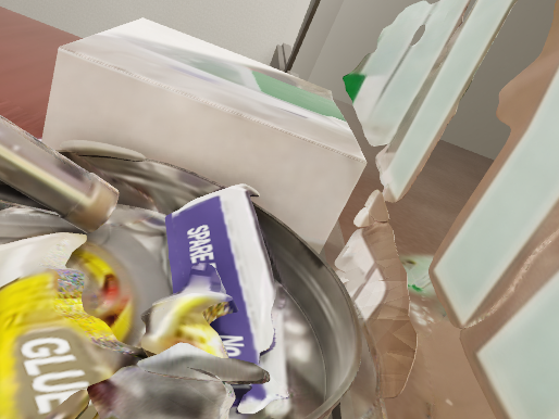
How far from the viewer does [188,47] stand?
0.398 m

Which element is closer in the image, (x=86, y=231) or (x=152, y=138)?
(x=86, y=231)

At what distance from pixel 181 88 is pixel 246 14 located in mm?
1236

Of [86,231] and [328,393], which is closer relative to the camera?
[328,393]

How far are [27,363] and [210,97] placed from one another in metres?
0.179

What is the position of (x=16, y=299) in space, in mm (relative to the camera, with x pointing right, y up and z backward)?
(-95, -32, -177)

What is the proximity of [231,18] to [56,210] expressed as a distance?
130.2 centimetres

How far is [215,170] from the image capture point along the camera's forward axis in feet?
0.980

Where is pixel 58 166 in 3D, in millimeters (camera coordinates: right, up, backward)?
(-106, 21, -237)

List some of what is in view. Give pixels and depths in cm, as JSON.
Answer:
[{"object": "cylinder", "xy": [62, 189], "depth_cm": 23.8}]

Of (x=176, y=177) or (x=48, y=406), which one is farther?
(x=176, y=177)

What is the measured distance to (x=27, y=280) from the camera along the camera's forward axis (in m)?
0.185

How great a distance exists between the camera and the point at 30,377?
0.158m

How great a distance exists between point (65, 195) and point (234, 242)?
0.085 meters

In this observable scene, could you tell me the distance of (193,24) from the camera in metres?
1.445

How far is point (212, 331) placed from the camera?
191 millimetres

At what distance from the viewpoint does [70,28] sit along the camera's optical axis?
4.814 feet

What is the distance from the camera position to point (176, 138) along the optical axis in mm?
291
